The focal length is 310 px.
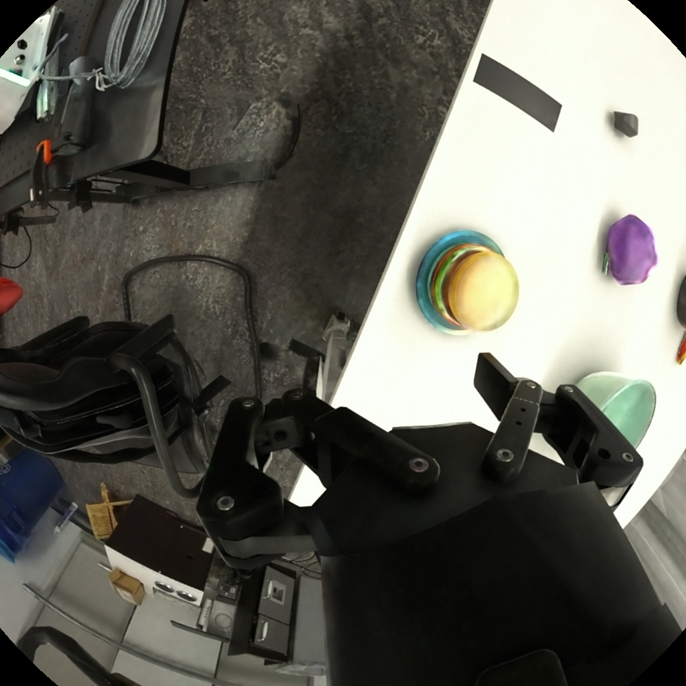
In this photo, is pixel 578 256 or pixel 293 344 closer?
pixel 578 256

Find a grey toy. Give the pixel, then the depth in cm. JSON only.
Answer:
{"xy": [617, 128], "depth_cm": 20.2}

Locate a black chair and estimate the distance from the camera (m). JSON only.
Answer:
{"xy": [120, 357], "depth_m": 0.451}

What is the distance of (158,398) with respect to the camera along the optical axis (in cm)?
58.1

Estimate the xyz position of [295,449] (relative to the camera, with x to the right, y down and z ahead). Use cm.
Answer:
(-1.9, 4.3, 11.8)

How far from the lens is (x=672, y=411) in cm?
36.2

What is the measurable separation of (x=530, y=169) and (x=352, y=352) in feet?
0.892

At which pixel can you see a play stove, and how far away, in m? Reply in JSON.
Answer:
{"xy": [134, 551], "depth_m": 1.135}

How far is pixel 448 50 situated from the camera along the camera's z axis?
742 millimetres

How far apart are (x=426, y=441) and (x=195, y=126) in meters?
1.256

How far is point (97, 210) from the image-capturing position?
925 millimetres

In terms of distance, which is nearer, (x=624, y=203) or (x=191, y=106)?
(x=624, y=203)

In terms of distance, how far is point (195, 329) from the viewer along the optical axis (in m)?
1.116

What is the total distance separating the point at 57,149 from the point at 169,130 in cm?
90.1

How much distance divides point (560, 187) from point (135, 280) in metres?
1.344

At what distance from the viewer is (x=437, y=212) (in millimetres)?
259

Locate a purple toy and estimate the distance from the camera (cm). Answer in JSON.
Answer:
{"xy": [630, 253], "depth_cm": 22.1}

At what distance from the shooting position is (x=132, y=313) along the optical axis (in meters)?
1.086

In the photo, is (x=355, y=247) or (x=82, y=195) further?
(x=355, y=247)

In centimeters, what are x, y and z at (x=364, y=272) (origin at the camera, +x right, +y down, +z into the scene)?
(7.4, -24.7, 105.2)

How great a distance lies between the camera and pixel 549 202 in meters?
0.251
